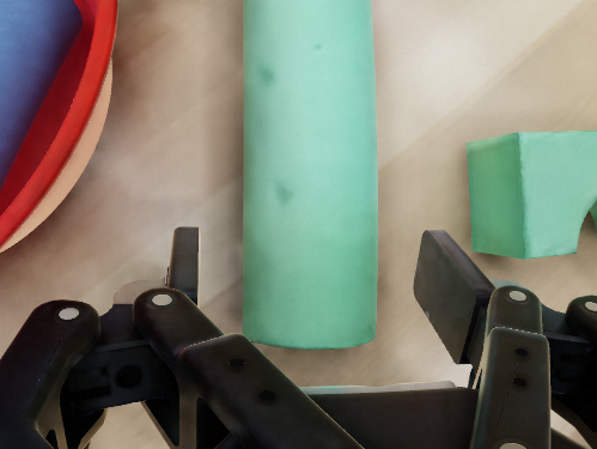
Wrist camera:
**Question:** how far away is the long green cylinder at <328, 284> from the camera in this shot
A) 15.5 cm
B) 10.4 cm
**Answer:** A) 15.5 cm

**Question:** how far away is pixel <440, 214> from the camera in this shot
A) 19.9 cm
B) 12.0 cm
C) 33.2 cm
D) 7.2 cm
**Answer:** A) 19.9 cm

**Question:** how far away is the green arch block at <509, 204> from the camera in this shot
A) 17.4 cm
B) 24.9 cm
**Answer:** A) 17.4 cm

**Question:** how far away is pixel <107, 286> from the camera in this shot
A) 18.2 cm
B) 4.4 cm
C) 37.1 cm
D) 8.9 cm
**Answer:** A) 18.2 cm

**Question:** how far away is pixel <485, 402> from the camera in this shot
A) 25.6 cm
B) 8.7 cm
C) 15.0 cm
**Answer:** B) 8.7 cm

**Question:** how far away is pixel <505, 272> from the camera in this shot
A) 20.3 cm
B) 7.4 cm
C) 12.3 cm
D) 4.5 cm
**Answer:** A) 20.3 cm

